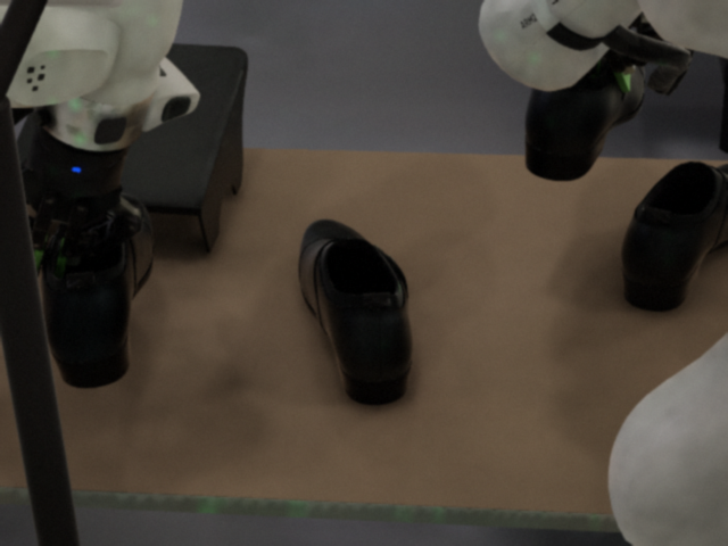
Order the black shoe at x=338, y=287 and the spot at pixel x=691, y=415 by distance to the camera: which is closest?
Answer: the spot at pixel x=691, y=415
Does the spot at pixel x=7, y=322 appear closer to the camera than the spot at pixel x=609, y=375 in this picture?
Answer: yes
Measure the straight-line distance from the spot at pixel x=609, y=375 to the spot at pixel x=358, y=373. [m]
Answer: 0.23 m
